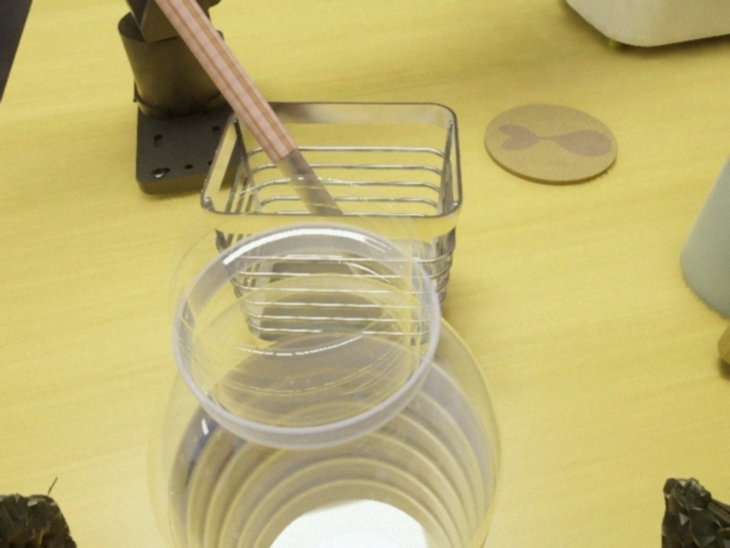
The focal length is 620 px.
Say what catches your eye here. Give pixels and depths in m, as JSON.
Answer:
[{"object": "pink striped utensil", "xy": [244, 92], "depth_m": 0.279}, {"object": "silver wire basket", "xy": [438, 112], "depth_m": 0.292}, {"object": "clear ribbed container", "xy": [343, 387], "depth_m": 0.085}, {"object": "round tan coaster", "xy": [553, 153], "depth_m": 0.421}]

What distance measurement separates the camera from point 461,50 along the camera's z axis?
1.738ft

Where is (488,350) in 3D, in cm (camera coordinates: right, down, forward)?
(6.3, 3.9, 32.0)

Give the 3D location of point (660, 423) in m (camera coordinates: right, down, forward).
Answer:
(0.137, 0.070, 0.289)

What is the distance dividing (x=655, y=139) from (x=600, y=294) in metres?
0.160

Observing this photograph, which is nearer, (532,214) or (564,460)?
(564,460)

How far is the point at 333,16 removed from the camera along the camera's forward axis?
1.906 feet

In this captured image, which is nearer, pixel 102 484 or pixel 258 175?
pixel 102 484

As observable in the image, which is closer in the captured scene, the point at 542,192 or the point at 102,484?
the point at 102,484

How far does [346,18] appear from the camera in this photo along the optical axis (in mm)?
577

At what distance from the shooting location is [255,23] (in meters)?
0.577

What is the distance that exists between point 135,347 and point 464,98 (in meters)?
0.305

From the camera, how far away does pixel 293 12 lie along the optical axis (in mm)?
589

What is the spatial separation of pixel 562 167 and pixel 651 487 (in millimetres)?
216

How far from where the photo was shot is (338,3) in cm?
60.0

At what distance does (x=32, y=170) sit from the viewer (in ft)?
1.429

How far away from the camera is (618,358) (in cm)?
31.4

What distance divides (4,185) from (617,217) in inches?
16.01
